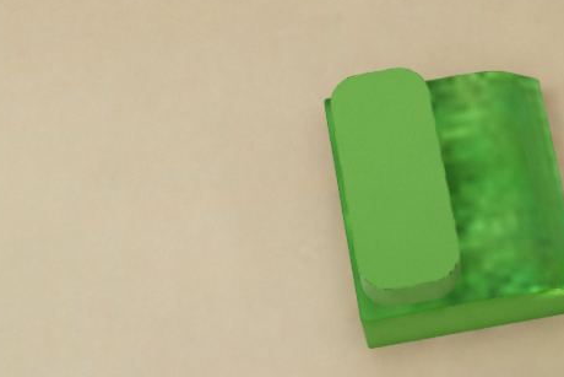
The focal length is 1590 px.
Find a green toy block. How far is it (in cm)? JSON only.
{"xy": [413, 222], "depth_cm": 40.0}
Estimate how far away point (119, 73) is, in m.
0.480
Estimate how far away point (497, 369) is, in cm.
44.2
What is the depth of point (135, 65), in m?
0.480
